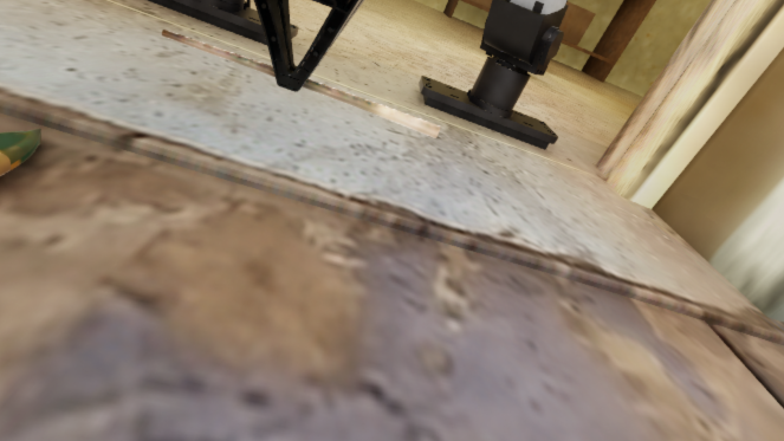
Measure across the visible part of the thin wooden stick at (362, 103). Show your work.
Physical size ≈ 9.2 cm
Opposite edges: (305, 82), (438, 132)
Apparent size = √((438 − 305)² + (132 − 82)²) = 142 px
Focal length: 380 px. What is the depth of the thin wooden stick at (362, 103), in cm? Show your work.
Depth = focal length × physical size ÷ apparent size = 380 × 9.2 ÷ 142 = 24.6 cm
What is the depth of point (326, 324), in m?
0.169
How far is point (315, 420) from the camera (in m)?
0.134
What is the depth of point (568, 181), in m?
0.442
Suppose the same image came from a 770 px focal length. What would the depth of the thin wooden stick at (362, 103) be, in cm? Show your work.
Depth = focal length × physical size ÷ apparent size = 770 × 9.2 ÷ 142 = 49.9 cm
